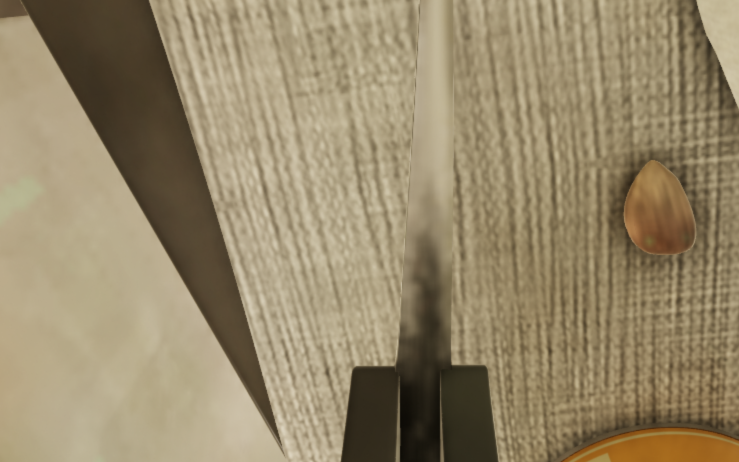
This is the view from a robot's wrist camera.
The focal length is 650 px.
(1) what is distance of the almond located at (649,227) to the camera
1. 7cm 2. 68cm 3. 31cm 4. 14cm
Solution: 4
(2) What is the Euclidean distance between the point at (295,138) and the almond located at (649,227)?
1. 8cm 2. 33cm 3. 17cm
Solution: 1
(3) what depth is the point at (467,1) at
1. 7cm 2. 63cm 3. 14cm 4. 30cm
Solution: 3
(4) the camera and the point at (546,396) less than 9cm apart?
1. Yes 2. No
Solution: 2
